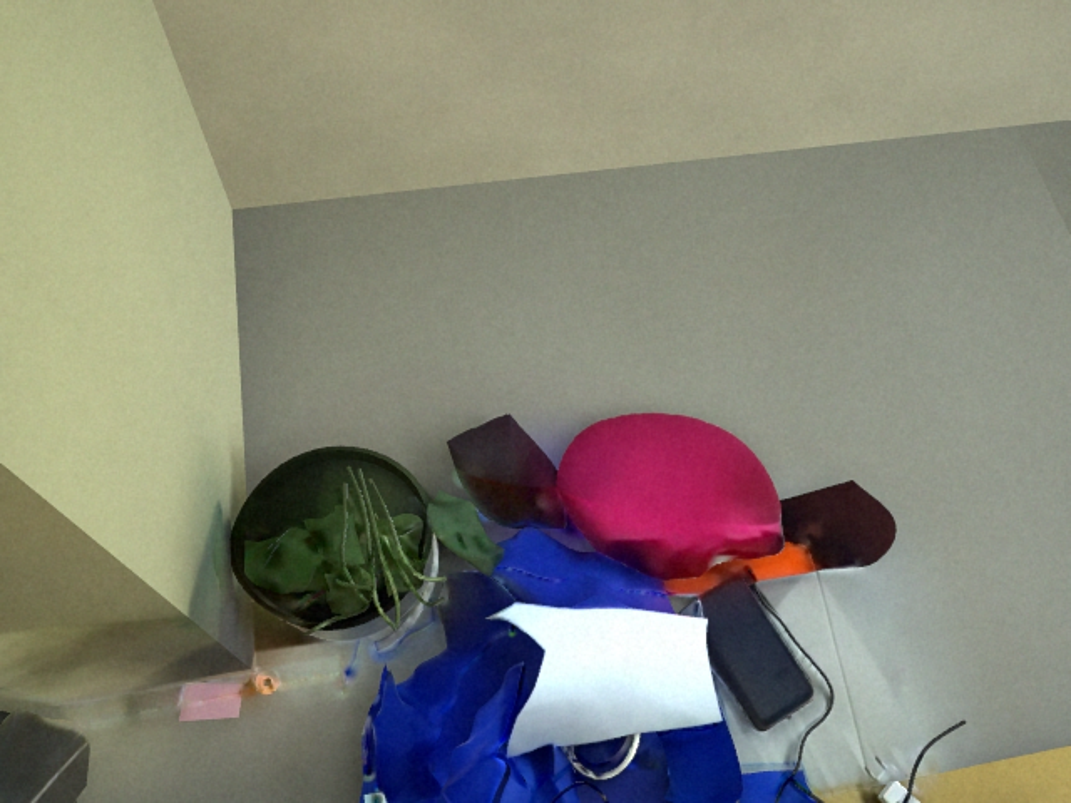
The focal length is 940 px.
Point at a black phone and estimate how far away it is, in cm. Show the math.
Location: (773, 696)
Endpoints: (706, 590), (787, 717)
Size in pixels = √((787 - 706)² + (717 - 590)²) = 151 px
Actual size ≈ 16.4 cm
Distance from the camera = focal length · actual size / size in pixels = 940 · 16.4 / 151 = 102.1 cm
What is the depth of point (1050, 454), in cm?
123.3
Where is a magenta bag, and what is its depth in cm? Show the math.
Location: (683, 516)
Endpoints: (570, 518), (766, 469)
Size in pixels = √((766 - 570)² + (518 - 469)²) = 202 px
Actual size ≈ 25.0 cm
Distance from the camera = focal length · actual size / size in pixels = 940 · 25.0 / 202 = 116.3 cm
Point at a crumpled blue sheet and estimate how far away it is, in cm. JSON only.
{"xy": [477, 785], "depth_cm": 98.0}
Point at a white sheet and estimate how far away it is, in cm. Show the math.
Location: (608, 688)
Endpoints: (592, 595), (615, 737)
Size in pixels = √((615 - 592)² + (737 - 595)²) = 144 px
Actual size ≈ 15.0 cm
Distance from the camera = focal length · actual size / size in pixels = 940 · 15.0 / 144 = 97.9 cm
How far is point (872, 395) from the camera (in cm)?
125.6
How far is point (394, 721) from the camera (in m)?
0.981
